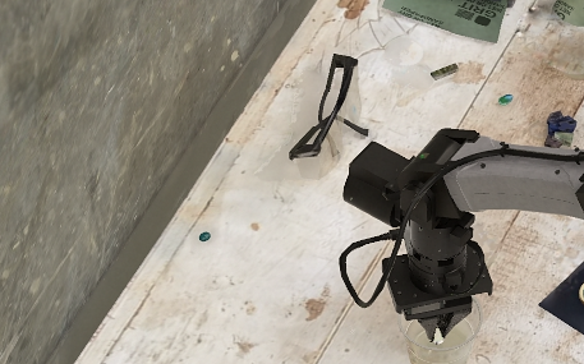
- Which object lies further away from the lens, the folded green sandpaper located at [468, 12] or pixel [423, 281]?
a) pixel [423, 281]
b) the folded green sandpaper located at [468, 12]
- b
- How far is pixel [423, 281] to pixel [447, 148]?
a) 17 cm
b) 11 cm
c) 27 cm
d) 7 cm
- a
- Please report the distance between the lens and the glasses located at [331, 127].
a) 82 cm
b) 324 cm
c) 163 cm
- b
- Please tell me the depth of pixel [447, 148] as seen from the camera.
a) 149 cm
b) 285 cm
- b
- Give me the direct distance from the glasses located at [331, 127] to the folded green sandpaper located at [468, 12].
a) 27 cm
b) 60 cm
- a
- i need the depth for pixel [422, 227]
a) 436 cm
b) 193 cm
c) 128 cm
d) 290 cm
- d
